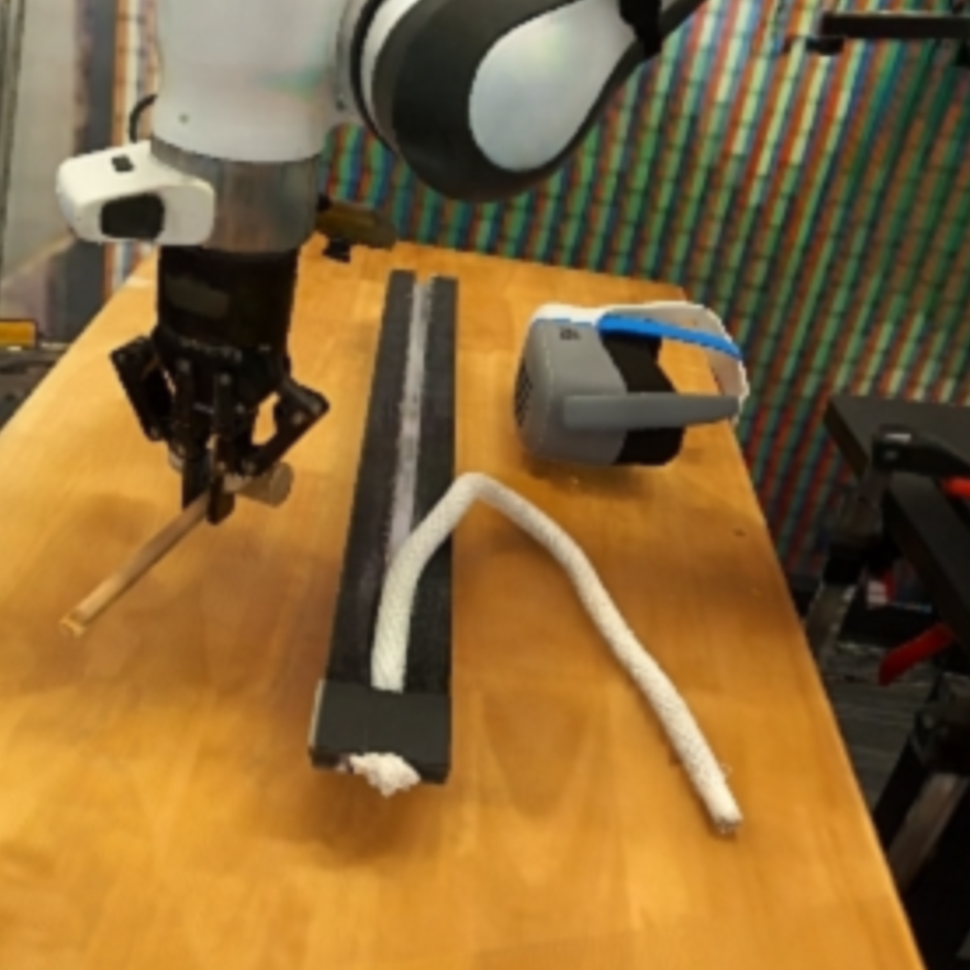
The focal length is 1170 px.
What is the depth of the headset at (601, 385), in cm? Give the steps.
Actual size ≈ 18.4 cm
Edge pixels: (514, 388), (745, 381)
Size in the image = √((745 − 514)² + (388 − 381)²) = 231 px
Depth = focal length × actual size ÷ size in the image = 1170 × 18.4 ÷ 231 = 93.2 cm
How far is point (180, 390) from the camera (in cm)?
65.7
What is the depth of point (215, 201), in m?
0.566
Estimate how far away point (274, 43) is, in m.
0.533
